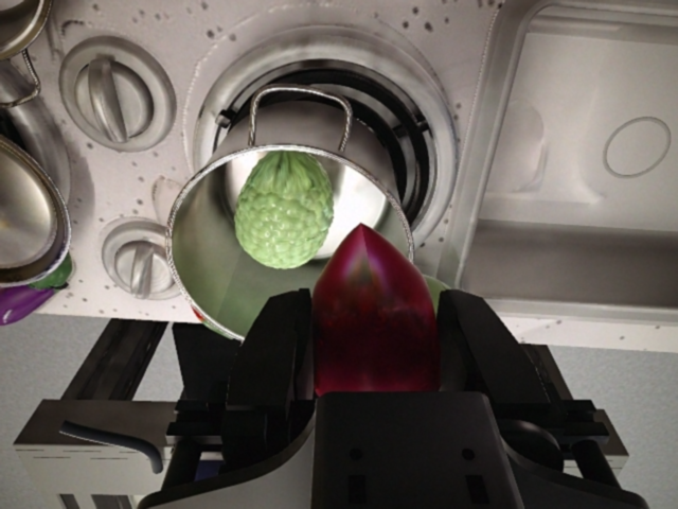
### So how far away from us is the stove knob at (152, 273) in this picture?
10.7 inches

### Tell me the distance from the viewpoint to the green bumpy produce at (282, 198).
7.5 inches

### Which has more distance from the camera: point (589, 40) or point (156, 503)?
point (589, 40)

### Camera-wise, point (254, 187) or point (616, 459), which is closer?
point (254, 187)

